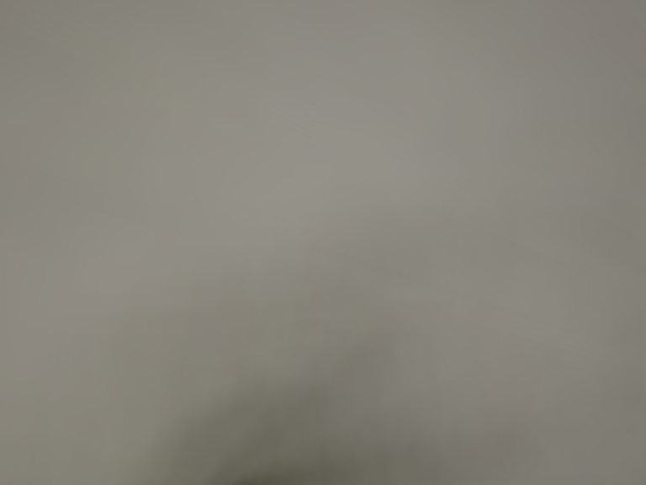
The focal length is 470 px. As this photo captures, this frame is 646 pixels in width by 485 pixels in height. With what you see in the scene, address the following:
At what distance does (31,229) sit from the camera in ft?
0.80

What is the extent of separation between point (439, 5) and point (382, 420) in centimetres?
26.1

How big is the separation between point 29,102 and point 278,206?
0.16 meters

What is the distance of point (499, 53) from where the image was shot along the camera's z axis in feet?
0.98

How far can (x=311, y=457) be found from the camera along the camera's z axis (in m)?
0.21

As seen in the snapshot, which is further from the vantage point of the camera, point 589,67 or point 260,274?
point 589,67

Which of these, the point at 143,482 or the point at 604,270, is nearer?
the point at 143,482

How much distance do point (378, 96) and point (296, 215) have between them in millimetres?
92

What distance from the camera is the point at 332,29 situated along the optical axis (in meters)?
0.30

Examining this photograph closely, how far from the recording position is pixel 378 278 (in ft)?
0.80

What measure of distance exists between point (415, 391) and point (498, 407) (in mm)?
40

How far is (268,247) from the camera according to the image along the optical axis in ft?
0.81

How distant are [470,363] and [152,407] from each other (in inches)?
5.98

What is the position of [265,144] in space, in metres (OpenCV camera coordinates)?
(-0.033, -0.056, 0.267)

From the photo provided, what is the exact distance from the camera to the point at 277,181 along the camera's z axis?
25.9 cm

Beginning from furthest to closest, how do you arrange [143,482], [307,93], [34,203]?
1. [307,93]
2. [34,203]
3. [143,482]

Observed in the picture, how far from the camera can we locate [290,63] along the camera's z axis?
28.8cm

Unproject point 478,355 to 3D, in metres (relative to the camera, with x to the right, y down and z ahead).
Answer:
(0.076, 0.056, 0.231)

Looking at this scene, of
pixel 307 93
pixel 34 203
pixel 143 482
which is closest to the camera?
pixel 143 482

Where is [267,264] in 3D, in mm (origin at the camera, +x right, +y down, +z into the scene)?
(-29, 12, 242)

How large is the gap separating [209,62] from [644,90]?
0.886 ft

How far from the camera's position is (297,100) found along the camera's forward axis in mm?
279

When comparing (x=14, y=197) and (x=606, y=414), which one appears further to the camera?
(x=14, y=197)
